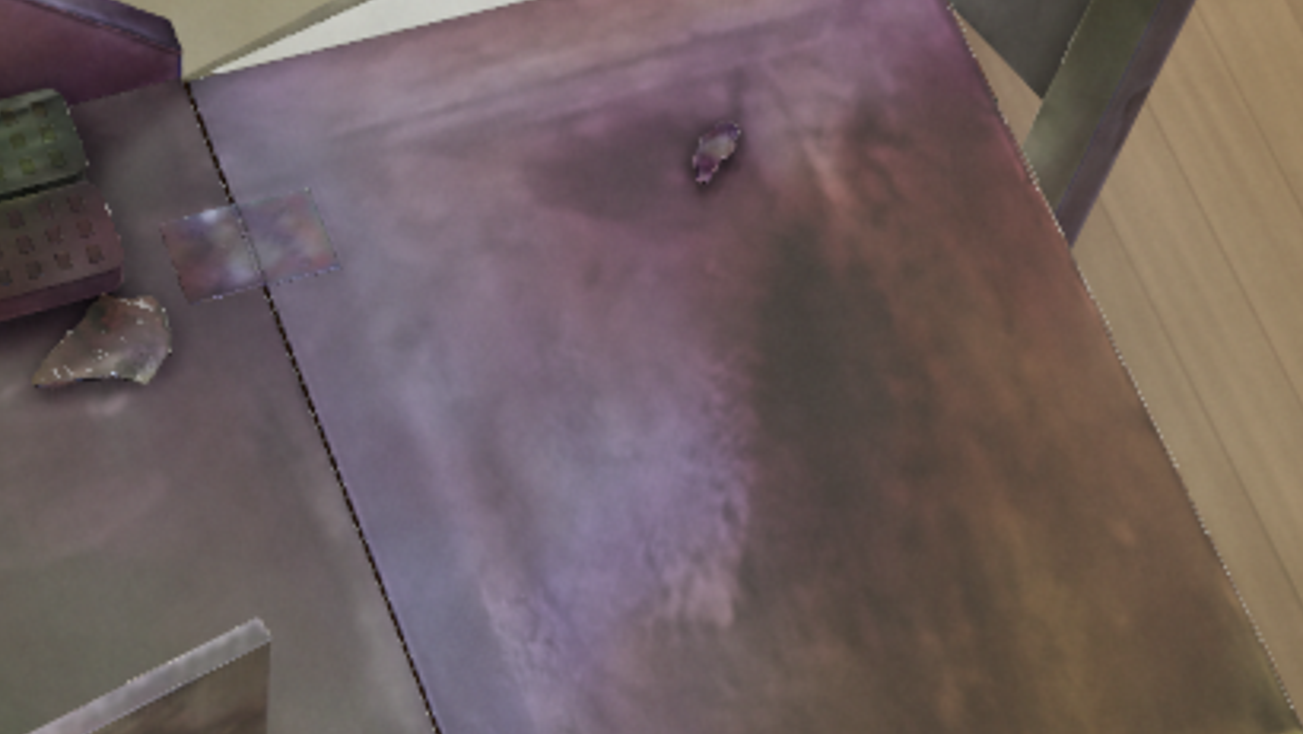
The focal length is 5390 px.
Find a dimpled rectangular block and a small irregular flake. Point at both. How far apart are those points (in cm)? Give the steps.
Dimpled rectangular block: at (27, 255), depth ≈ 221.3 cm
Small irregular flake: at (87, 351), depth ≈ 220.6 cm
Offset across the image ≈ 4.6 cm
Depth offset = 221.3 − 220.6 = 0.7 cm
Straight-line distance = √(offset across the image² + depth offset²) = √(4.6² + 0.7²) = 4.7 cm
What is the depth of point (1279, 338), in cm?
318.4
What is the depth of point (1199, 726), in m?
2.134
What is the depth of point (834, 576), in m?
2.165
